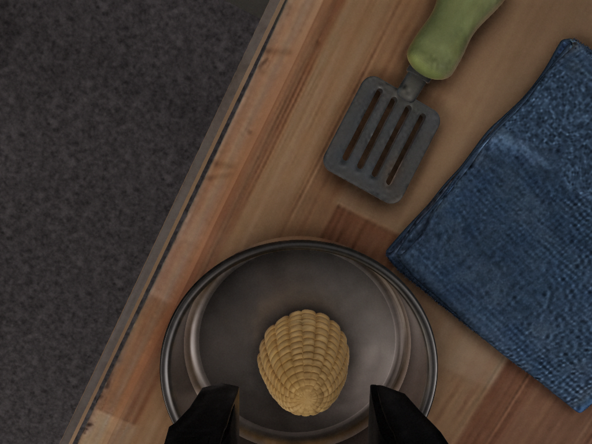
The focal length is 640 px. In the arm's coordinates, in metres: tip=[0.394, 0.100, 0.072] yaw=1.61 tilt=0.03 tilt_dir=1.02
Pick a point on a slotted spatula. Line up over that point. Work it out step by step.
Slotted spatula: at (441, 26)
Spot straight below the gripper: (303, 401)
Error right in the image ≈ 0.046 m
Error up in the image ≈ 0.122 m
Image right, in the arm's axes = (cos(yaw), sin(yaw)) = (cos(1.61), sin(1.61)) = (-0.039, 0.999)
Image up, in the arm's axes = (-sin(yaw), cos(yaw)) = (-0.999, -0.039)
Move = error right × image right + error up × image up = 0.046 × (-0.039, 0.999) + 0.122 × (-0.999, -0.039) = (-0.124, 0.041) m
New position = tip + move = (0.394, 0.100) + (-0.124, 0.041) = (0.270, 0.141) m
Distance to move = √((-0.124)² + 0.041²) = 0.131 m
Already lined up (within 0.02 m)? 0.131 ≥ 0.02, so no
